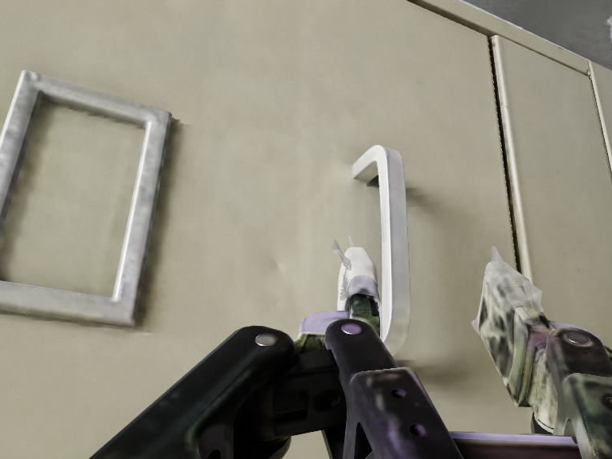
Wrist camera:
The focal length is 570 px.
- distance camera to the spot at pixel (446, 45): 13.2 in
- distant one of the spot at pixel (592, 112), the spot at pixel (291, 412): The spot at pixel (592, 112)
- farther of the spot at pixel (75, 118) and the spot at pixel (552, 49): The spot at pixel (552, 49)
